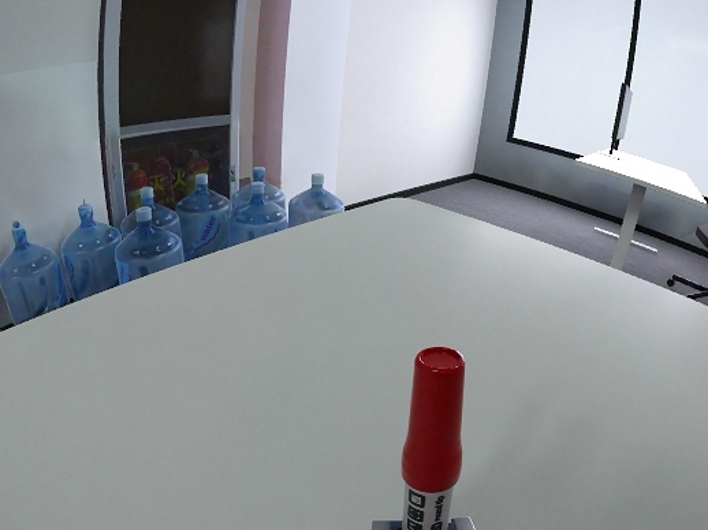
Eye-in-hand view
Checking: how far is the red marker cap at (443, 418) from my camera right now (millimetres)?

75 mm

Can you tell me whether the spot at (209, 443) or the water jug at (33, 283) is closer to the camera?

the spot at (209, 443)

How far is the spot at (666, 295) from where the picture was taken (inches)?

17.4 in

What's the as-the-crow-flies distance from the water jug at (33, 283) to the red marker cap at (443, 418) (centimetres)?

156.5 cm

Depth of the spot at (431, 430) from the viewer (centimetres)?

7.6 cm

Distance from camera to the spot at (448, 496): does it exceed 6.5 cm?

yes

